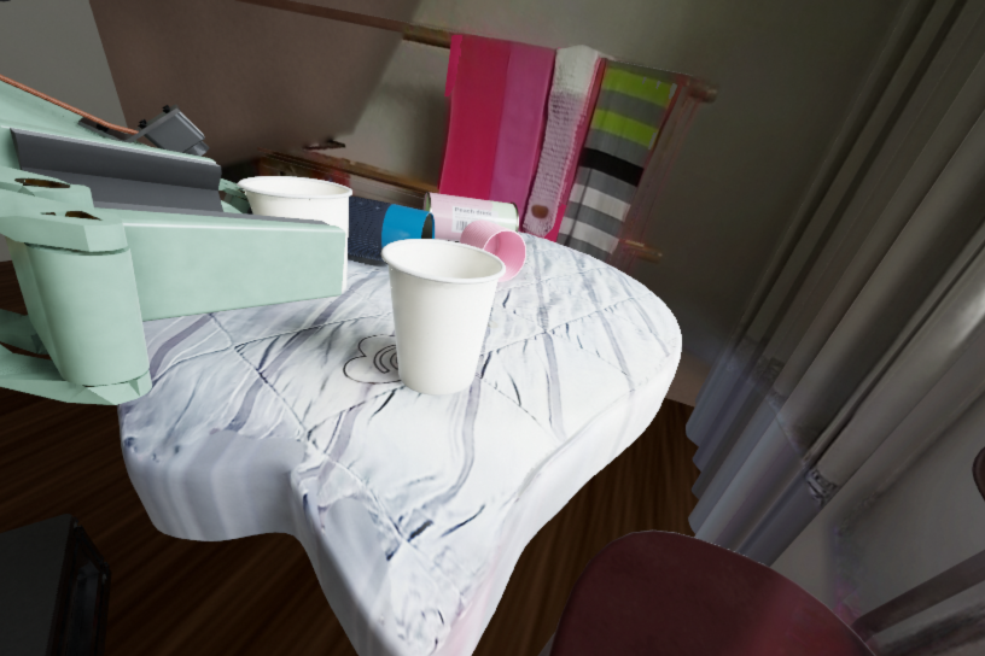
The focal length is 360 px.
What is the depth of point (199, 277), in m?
0.087
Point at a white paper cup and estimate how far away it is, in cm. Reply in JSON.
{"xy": [447, 344], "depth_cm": 21.5}
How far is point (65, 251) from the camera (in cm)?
5.5
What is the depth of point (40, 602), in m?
0.390
